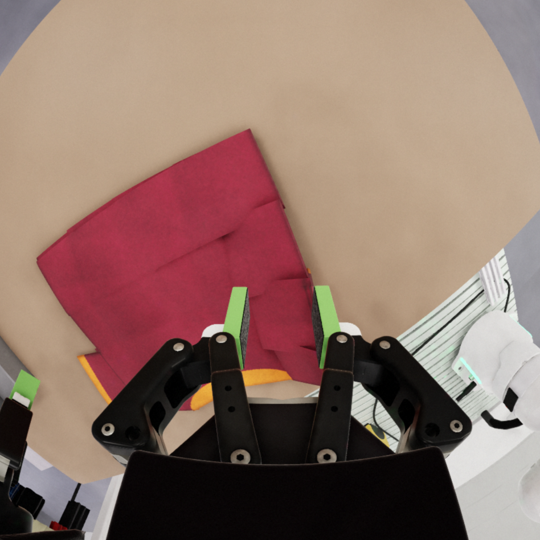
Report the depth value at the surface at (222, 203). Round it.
It's about 0.25 m away.
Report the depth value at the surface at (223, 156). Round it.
It's about 0.23 m away.
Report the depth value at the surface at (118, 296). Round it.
It's about 0.28 m away.
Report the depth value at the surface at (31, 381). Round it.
It's about 0.19 m away.
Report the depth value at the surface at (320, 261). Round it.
It's about 0.28 m away.
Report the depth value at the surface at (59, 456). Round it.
It's about 0.43 m away.
